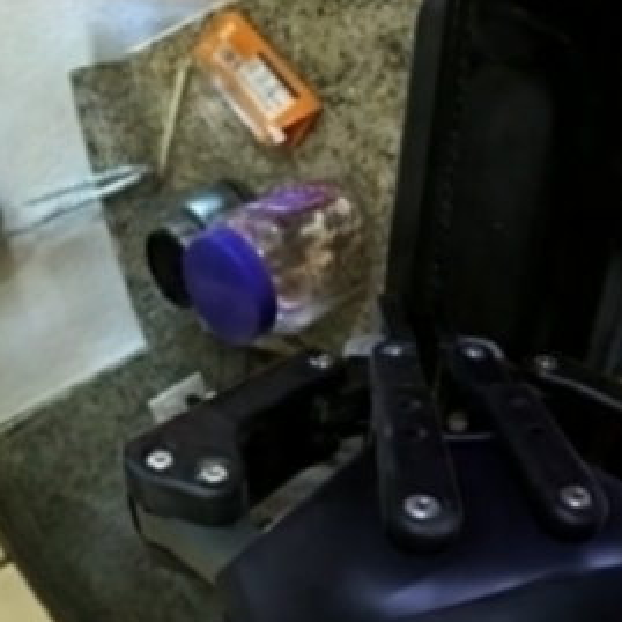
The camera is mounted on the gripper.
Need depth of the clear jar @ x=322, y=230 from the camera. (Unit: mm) 491 mm
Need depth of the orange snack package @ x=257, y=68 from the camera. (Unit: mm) 528 mm
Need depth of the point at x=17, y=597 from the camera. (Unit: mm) 383 mm
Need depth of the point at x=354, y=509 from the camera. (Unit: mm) 81 mm
